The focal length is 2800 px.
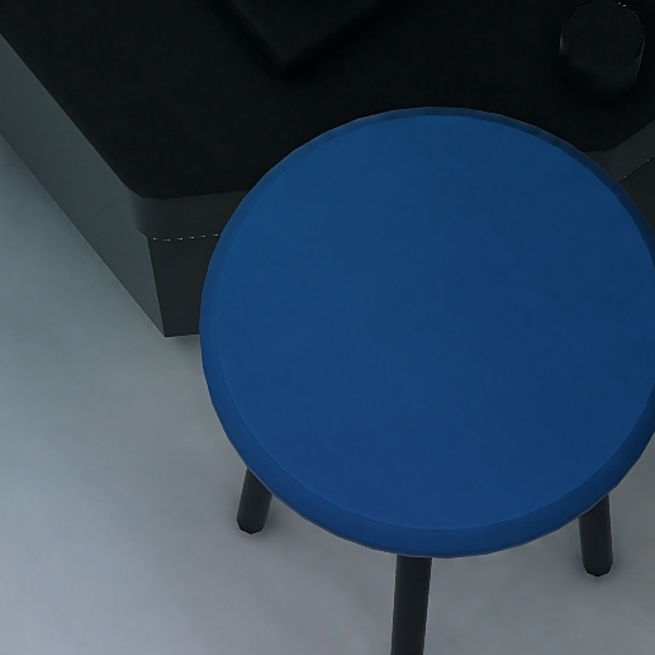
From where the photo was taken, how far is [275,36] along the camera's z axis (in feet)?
5.978

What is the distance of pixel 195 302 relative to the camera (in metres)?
1.994

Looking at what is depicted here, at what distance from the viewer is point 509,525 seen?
62.17 inches

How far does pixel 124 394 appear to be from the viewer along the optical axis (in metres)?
2.070

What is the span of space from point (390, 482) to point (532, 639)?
445 mm

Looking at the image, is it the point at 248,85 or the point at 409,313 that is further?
the point at 248,85

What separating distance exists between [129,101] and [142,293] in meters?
0.217

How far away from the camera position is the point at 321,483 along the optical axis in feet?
5.209

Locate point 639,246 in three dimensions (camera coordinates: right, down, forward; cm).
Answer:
(18.3, -4.8, 164.1)

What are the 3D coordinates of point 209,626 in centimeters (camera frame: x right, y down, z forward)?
(-8.4, 21.4, 200.3)

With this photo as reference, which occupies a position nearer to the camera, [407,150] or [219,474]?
[407,150]

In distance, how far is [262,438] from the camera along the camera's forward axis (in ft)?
5.243

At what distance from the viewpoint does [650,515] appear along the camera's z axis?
2031 mm

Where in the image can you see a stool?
(374,260)

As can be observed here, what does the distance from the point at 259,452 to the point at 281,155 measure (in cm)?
29.1

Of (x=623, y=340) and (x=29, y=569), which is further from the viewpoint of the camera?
(x=29, y=569)

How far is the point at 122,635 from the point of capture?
6.565 feet

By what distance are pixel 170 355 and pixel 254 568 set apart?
6.97 inches
